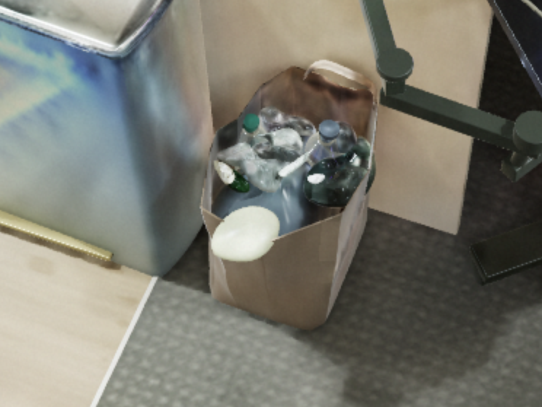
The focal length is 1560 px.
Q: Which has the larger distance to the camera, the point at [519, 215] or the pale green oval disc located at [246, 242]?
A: point at [519, 215]
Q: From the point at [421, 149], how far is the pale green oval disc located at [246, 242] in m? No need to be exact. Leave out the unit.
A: 0.4
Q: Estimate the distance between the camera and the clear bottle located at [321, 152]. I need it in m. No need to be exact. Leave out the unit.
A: 2.5
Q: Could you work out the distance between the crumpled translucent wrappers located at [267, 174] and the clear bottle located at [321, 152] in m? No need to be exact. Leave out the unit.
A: 0.1
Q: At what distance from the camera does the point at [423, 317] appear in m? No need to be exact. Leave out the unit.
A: 2.7
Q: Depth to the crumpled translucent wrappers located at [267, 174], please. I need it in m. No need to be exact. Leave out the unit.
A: 2.5
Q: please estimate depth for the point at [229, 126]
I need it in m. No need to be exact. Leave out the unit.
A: 2.5
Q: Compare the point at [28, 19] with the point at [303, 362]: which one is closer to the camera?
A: point at [28, 19]
